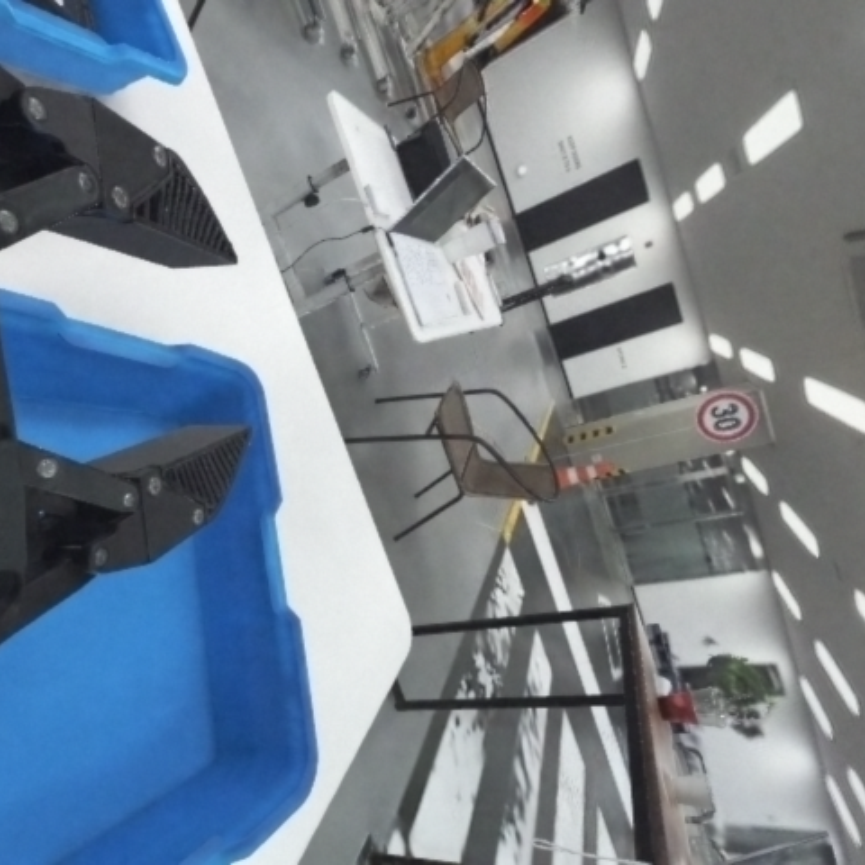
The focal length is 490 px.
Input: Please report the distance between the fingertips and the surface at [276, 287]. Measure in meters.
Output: About 0.439 m.
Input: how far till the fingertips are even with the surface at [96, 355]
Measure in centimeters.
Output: 9.7 cm along the approach axis.
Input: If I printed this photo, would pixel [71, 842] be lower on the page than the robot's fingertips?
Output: Yes.
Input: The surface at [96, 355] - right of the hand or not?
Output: No.
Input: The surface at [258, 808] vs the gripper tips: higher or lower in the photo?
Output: The surface at [258, 808] is lower in the photo.
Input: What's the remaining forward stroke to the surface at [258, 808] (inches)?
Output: I'd say 2.6 in.
